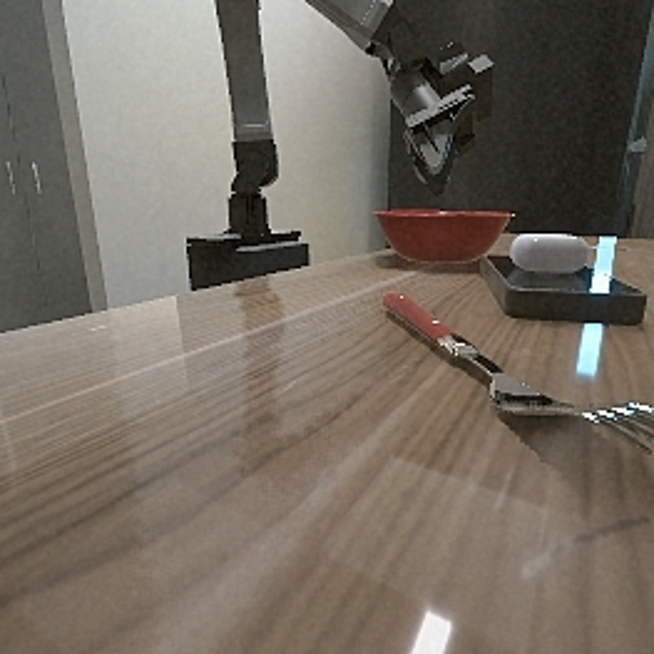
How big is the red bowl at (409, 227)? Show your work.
Real span ≈ 12.3 cm
Edges: (385, 237), (499, 237)
Span in the image = 499 - 385 = 114 px
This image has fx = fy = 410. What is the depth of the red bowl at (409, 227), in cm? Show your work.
Depth = focal length * real span / span in the image = 410 * 12.3 / 114 = 44.2 cm
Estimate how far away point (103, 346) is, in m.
0.197
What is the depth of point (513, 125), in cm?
186.7
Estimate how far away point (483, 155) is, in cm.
197.9
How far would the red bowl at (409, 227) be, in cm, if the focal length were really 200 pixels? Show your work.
Depth = focal length * real span / span in the image = 200 * 12.3 / 114 = 21.6 cm
